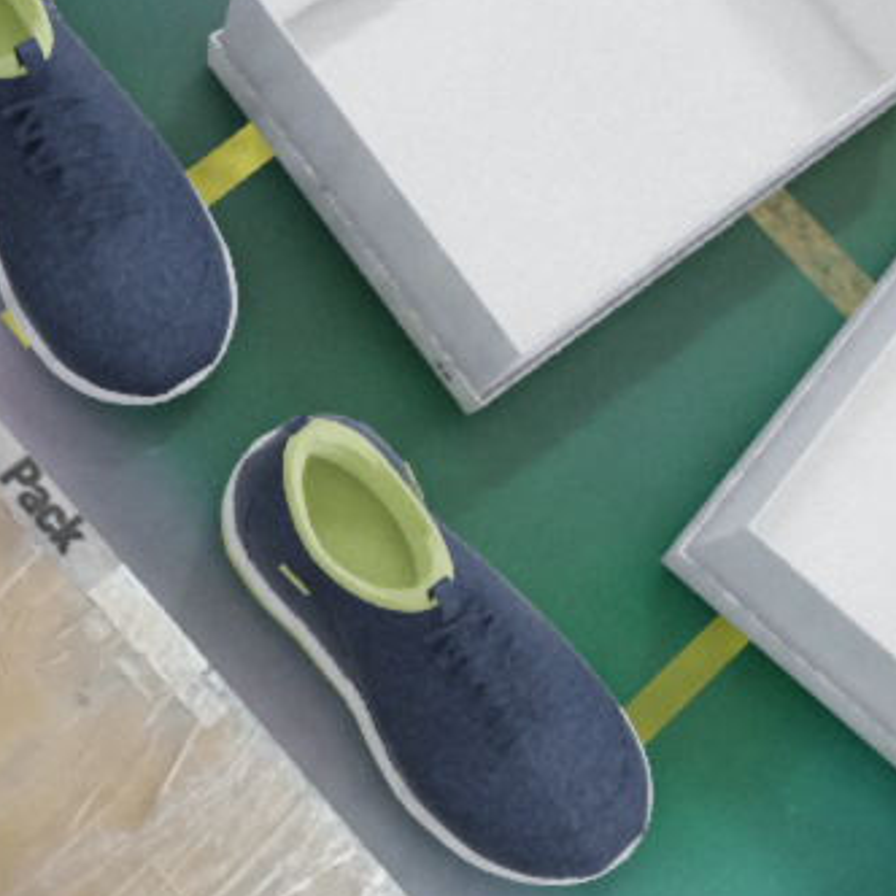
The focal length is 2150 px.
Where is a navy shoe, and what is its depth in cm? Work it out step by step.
Position in the image: (354, 541)
Endpoints: (245, 456), (614, 865)
Apparent span = sqrt((614 - 245)^2 + (865 - 456)^2) = 551 px
Physical span ≈ 25.5 cm
Distance = focal length * physical span / apparent span = 2150 * 25.5 / 551 = 99.5 cm
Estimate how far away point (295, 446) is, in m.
0.946
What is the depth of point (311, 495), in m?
1.019
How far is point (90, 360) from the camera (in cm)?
100.4
